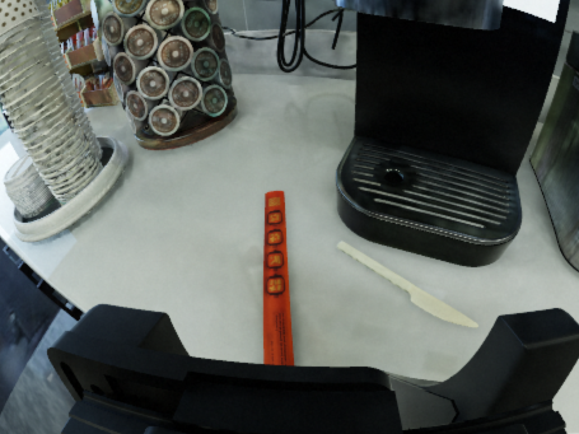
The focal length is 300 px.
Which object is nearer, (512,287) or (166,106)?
(512,287)

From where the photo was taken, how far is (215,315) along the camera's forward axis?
0.250 m

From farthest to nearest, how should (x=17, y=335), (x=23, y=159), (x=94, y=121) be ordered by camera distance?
(x=17, y=335) > (x=94, y=121) > (x=23, y=159)

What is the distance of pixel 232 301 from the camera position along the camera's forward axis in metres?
0.258

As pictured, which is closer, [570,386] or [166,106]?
[570,386]

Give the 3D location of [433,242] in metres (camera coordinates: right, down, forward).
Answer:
(0.128, 0.022, 0.251)

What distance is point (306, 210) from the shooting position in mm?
327

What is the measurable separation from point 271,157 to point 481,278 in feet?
0.967

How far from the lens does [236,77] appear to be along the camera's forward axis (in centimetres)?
66.6

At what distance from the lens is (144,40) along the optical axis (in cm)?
32.6

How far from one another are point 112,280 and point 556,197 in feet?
1.709

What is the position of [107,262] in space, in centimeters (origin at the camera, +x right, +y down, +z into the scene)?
(-20.8, 5.0, 30.3)

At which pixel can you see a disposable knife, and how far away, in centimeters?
[429,303], 23.1 centimeters

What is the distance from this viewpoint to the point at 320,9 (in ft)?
1.680

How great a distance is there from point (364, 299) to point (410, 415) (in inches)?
6.44

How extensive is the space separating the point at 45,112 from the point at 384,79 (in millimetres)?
397

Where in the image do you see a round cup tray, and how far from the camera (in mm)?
(113, 167), 398 mm

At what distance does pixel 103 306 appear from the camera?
0.175 feet

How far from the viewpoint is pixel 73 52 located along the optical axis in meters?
0.586
